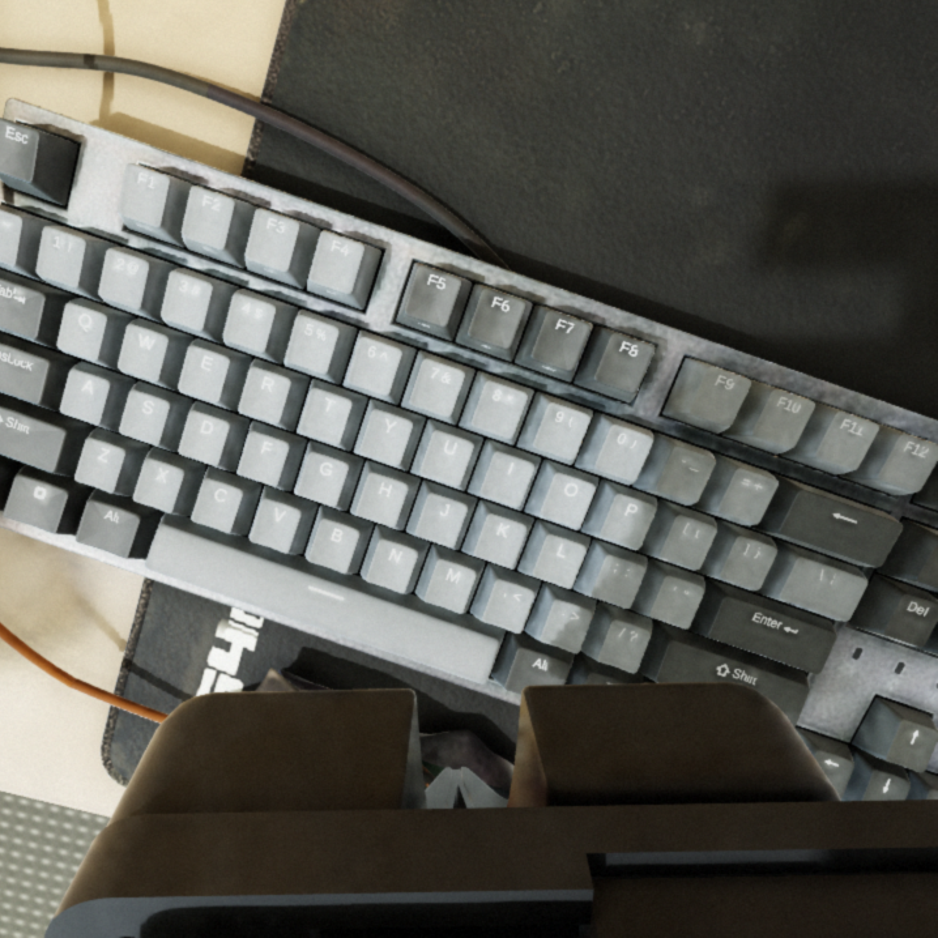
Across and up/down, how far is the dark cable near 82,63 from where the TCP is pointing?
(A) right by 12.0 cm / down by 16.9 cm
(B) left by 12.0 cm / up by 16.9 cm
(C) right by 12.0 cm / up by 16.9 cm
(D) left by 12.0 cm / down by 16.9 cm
B

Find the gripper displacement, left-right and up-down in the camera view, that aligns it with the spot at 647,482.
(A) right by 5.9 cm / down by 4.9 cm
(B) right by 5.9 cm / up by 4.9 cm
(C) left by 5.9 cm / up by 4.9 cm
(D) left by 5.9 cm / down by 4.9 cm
B

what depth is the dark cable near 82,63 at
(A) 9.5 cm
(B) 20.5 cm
B

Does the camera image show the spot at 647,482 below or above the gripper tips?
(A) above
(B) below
A

